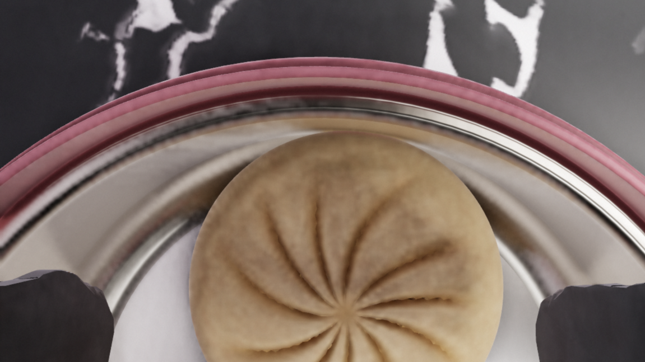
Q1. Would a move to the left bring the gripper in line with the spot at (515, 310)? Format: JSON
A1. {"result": false}

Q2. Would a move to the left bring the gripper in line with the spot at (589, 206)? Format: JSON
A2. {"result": false}

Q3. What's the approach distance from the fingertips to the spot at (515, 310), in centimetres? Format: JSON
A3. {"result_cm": 4.0}

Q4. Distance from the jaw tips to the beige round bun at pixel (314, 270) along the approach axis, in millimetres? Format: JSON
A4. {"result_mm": 16}

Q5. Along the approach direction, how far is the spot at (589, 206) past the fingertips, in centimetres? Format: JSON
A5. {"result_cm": 1.1}

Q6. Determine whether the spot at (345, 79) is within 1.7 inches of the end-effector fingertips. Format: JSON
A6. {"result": true}

